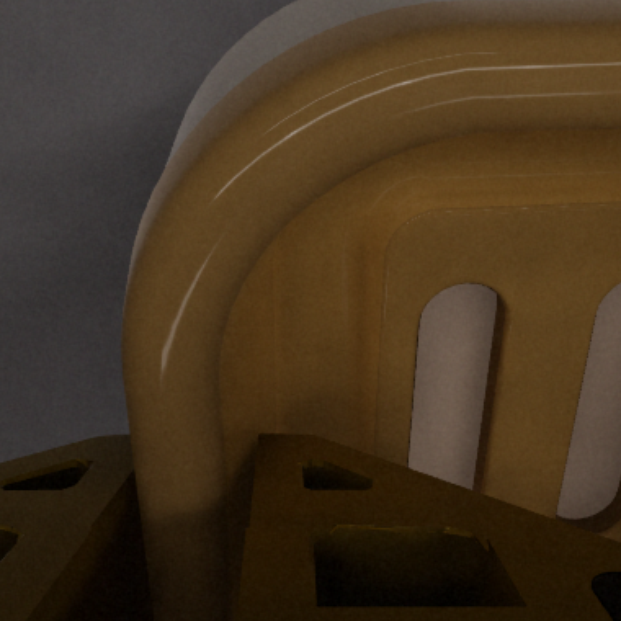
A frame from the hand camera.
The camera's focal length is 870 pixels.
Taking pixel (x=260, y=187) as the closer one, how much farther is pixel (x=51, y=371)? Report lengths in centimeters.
13.4

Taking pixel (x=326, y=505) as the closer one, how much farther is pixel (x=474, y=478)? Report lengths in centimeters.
4.0

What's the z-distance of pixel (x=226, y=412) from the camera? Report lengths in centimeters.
6.2

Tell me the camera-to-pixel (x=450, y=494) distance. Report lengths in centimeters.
6.1

